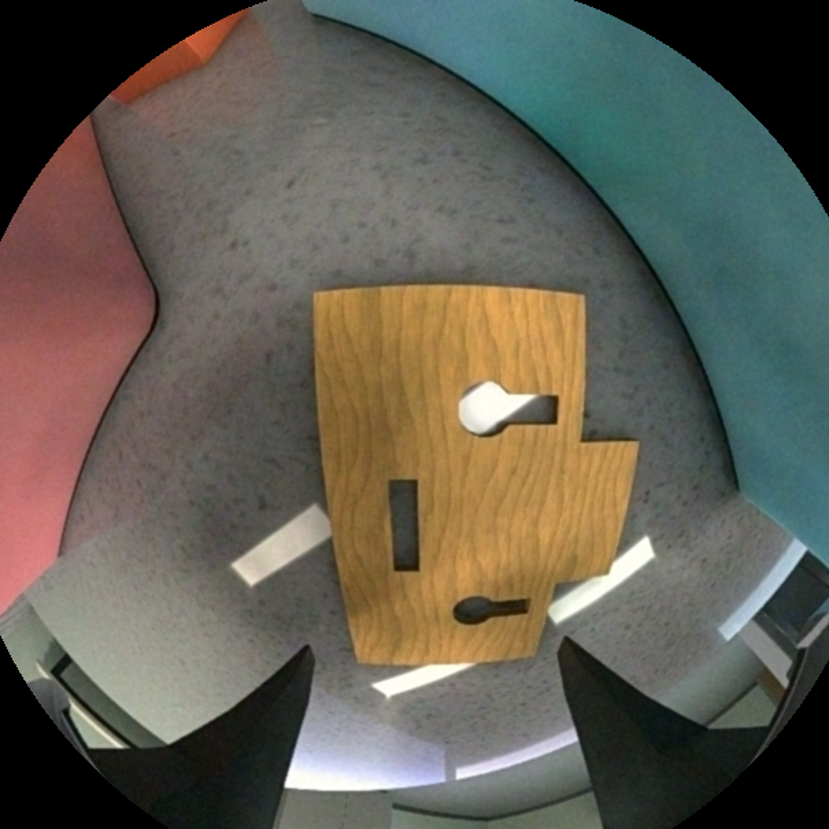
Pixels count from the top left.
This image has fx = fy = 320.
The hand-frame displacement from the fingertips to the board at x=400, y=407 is 1.1 cm left, 8.1 cm up and 1.4 cm forward.
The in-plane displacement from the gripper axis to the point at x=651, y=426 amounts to 7.0 cm right and 7.6 cm up.
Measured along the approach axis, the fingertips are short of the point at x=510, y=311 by 1.4 cm.
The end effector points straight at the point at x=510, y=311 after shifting 1.7 cm right and 10.6 cm up.
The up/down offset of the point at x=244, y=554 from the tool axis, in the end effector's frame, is 2.8 cm up.
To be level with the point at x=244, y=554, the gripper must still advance 1.8 cm.
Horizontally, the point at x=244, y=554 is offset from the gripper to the left.
